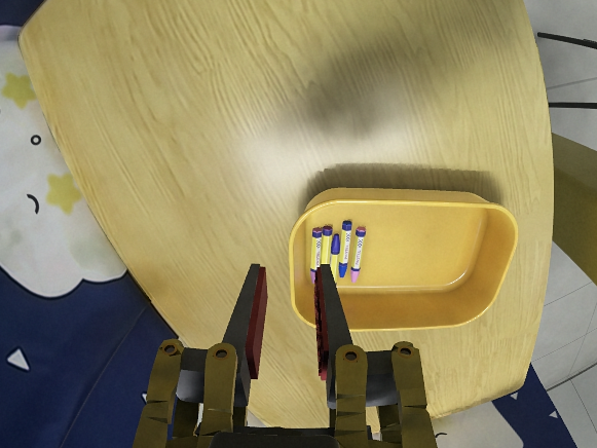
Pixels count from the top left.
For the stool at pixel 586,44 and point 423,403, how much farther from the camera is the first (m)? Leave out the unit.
0.461
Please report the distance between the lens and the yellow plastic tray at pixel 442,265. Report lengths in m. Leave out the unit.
0.356
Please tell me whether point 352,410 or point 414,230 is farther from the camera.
point 414,230
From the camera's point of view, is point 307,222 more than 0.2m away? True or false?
True.
